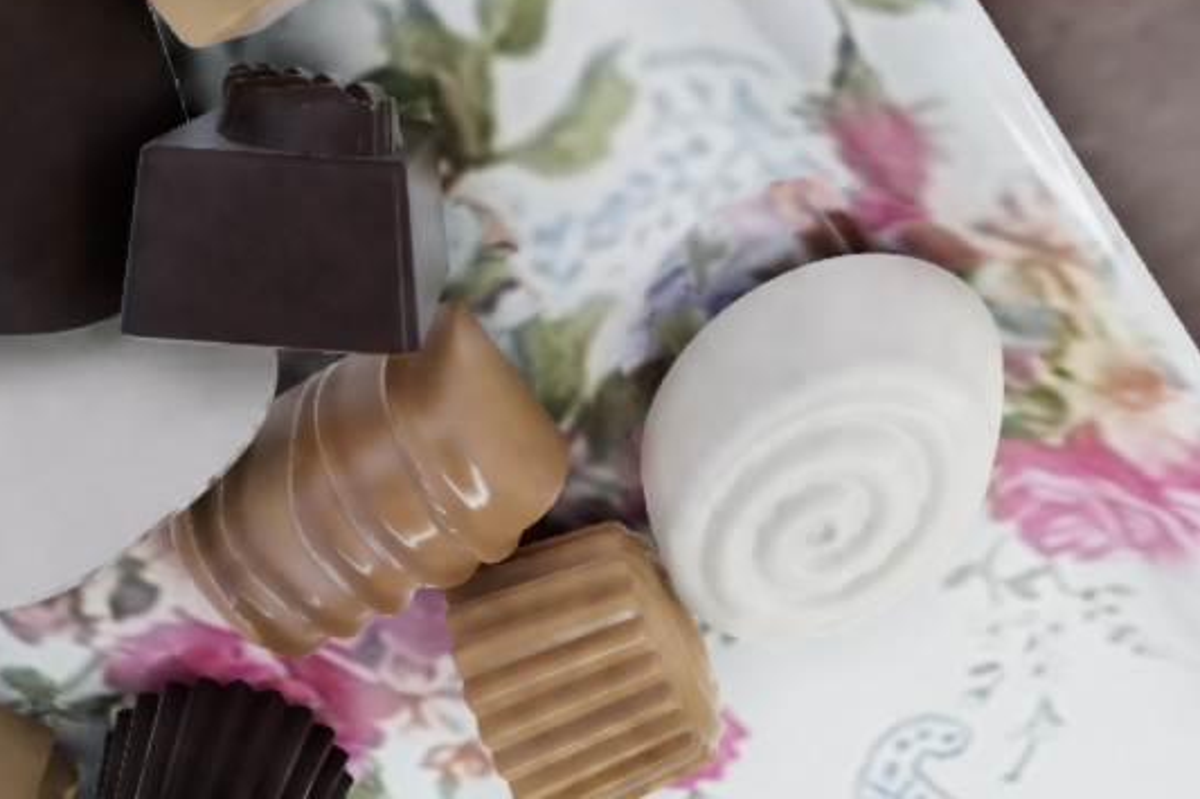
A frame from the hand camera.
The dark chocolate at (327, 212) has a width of 0.9 in.
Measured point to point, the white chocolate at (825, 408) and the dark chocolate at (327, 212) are 1.6 in apart.
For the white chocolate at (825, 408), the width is 1.3 in.
